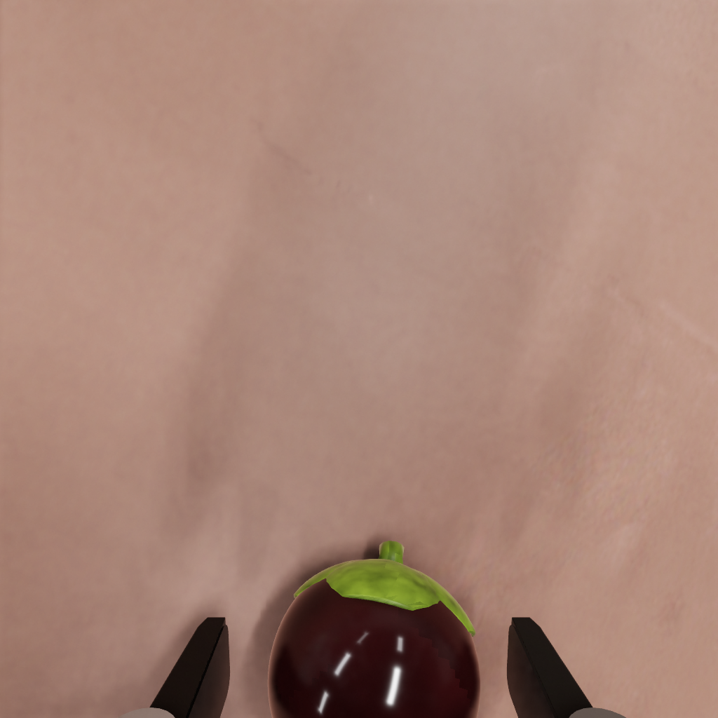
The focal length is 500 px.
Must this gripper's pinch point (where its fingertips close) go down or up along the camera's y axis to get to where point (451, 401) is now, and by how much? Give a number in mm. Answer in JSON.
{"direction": "up", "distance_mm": 69}

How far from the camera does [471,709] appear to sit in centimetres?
12.8

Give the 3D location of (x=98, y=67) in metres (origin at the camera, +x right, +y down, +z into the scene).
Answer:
(-0.085, -0.095, 0.163)

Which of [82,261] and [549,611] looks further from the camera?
[549,611]

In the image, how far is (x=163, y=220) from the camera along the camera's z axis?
0.167m

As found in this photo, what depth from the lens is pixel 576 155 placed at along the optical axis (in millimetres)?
182

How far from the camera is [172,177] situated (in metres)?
0.167

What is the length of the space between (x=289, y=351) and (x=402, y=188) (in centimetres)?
6.9

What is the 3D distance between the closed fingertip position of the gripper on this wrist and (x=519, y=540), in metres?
0.063

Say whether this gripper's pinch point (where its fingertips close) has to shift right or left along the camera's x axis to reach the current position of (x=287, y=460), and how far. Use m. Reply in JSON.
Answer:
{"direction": "left", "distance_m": 0.028}

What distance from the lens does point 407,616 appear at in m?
0.129

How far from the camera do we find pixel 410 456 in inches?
7.01

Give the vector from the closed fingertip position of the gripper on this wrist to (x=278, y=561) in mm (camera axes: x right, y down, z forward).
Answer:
(-31, -14, 14)

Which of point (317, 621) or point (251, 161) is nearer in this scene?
point (317, 621)

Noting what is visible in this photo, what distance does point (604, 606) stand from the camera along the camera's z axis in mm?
188

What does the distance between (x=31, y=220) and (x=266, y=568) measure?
0.455 feet

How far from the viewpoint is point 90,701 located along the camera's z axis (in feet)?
0.552

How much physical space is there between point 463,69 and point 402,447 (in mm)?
135

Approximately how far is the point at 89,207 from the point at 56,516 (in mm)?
102

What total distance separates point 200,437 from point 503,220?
0.426 feet

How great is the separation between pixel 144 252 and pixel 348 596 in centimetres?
12.4

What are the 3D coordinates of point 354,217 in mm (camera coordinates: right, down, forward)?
(-2, -49, 174)

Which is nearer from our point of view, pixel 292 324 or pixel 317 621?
pixel 317 621

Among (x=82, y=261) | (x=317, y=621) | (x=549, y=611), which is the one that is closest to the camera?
(x=317, y=621)

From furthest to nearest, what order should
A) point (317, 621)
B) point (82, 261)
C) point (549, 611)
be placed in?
point (549, 611) → point (82, 261) → point (317, 621)

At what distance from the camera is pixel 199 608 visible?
0.171 m

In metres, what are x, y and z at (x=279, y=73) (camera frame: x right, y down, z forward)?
(-0.027, -0.096, 0.170)
